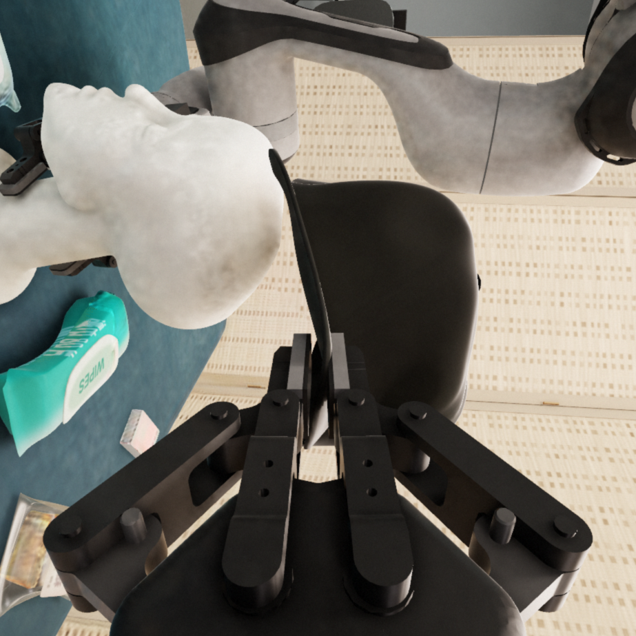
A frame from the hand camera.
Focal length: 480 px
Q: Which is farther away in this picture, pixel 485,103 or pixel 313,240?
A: pixel 485,103
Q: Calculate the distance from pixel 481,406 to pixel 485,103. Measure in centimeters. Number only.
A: 73.4
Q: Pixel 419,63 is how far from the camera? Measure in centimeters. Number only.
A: 45.0
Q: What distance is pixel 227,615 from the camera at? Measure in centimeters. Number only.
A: 9.5
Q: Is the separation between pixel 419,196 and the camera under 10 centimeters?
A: nope
